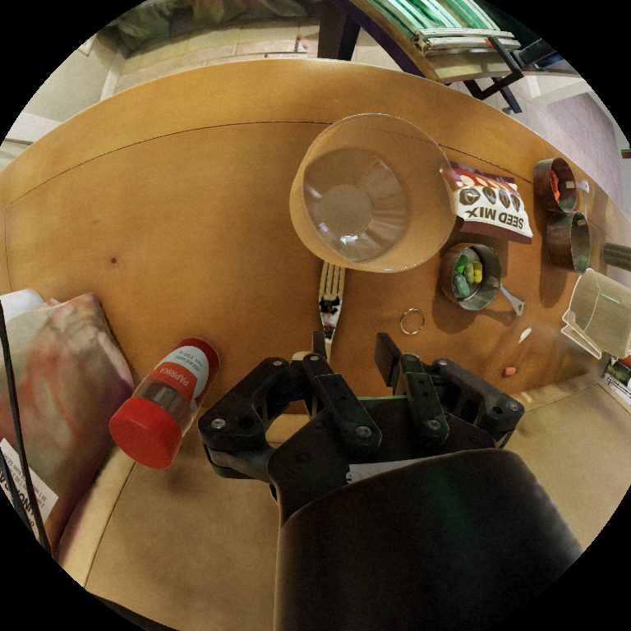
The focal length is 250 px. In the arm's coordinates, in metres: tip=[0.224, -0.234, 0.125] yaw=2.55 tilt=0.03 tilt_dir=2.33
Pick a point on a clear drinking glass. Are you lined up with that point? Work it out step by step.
Clear drinking glass: pixel (364, 185)
Where the gripper would land: (338, 316)
Gap right in the image ≈ 0.015 m
Gap up in the image ≈ 0.119 m
Image right, in the arm's axes = (cos(yaw), sin(yaw)) = (cos(2.55), sin(2.55)) = (-0.830, 0.558)
Image up, in the arm's axes = (-sin(yaw), cos(yaw)) = (-0.558, -0.830)
Move = gap right * image right + gap up * image up = 0.015 * (-0.830, 0.558) + 0.119 * (-0.558, -0.830) = (-0.079, -0.090) m
Target = tip + move = (0.224, -0.234) + (-0.079, -0.090) = (0.145, -0.324) m
Distance to move = sqrt((-0.079)^2 + (-0.090)^2) = 0.120 m
Lined up (within 0.02 m)? 0.120 >= 0.02, so no
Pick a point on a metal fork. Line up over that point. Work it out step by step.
Metal fork: pixel (332, 307)
Where the gripper would land: (338, 316)
Gap right in the image ≈ -0.005 m
Gap up in the image ≈ 0.007 m
Image right, in the arm's axes = (cos(yaw), sin(yaw)) = (cos(2.55), sin(2.55)) = (-0.830, 0.558)
Image up, in the arm's axes = (-sin(yaw), cos(yaw)) = (-0.558, -0.830)
Move = gap right * image right + gap up * image up = -0.005 * (-0.830, 0.558) + 0.007 * (-0.558, -0.830) = (0.000, -0.009) m
Target = tip + move = (0.224, -0.234) + (0.000, -0.009) = (0.224, -0.243) m
Distance to move = sqrt(0.000^2 + (-0.009)^2) = 0.009 m
Lined up before moving (within 0.02 m)? 0.009 < 0.02, so yes
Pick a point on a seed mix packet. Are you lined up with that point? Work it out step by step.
Seed mix packet: pixel (482, 212)
Where the gripper would land: (338, 316)
Gap right in the image ≈ 0.121 m
Gap up in the image ≈ 0.111 m
Image right, in the arm's axes = (cos(yaw), sin(yaw)) = (cos(2.55), sin(2.55)) = (-0.830, 0.558)
Image up, in the arm's axes = (-sin(yaw), cos(yaw)) = (-0.558, -0.830)
Move = gap right * image right + gap up * image up = 0.121 * (-0.830, 0.558) + 0.111 * (-0.558, -0.830) = (-0.162, -0.025) m
Target = tip + move = (0.224, -0.234) + (-0.162, -0.025) = (0.062, -0.259) m
Distance to move = sqrt((-0.162)^2 + (-0.025)^2) = 0.164 m
Lined up (within 0.02 m)? 0.164 >= 0.02, so no
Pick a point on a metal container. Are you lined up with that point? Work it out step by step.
Metal container: pixel (542, 171)
Where the gripper would land: (338, 316)
Gap right in the image ≈ 0.239 m
Gap up in the image ≈ 0.193 m
Image right, in the arm's axes = (cos(yaw), sin(yaw)) = (cos(2.55), sin(2.55)) = (-0.830, 0.558)
Image up, in the arm's axes = (-sin(yaw), cos(yaw)) = (-0.558, -0.830)
Move = gap right * image right + gap up * image up = 0.239 * (-0.830, 0.558) + 0.193 * (-0.558, -0.830) = (-0.306, -0.027) m
Target = tip + move = (0.224, -0.234) + (-0.306, -0.027) = (-0.082, -0.261) m
Distance to move = sqrt((-0.306)^2 + (-0.027)^2) = 0.307 m
Lined up (within 0.02 m)? 0.307 >= 0.02, so no
